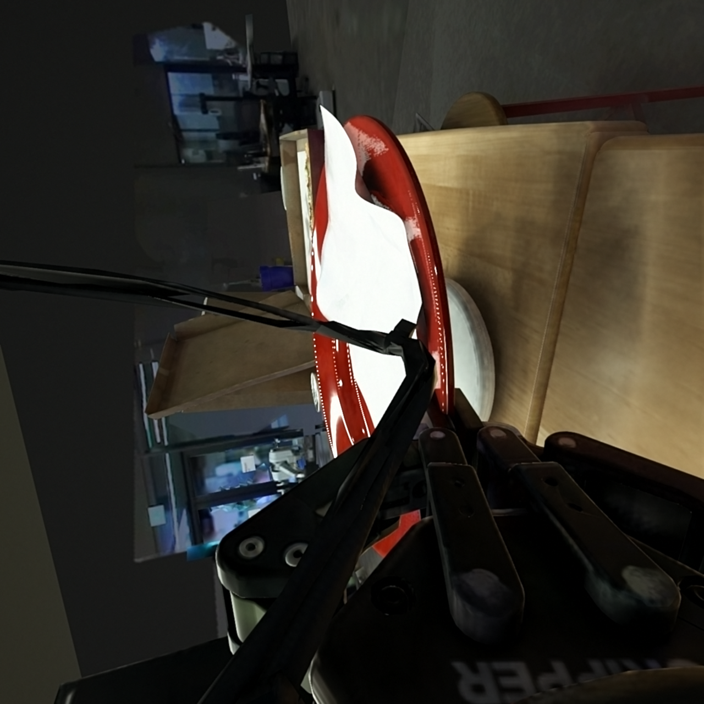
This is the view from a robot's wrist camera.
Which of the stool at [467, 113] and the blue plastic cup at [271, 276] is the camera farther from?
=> blue plastic cup
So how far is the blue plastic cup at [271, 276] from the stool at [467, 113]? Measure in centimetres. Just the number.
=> 73.6
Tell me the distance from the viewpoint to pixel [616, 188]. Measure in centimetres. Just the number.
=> 20.5
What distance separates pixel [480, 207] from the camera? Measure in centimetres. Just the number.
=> 32.3
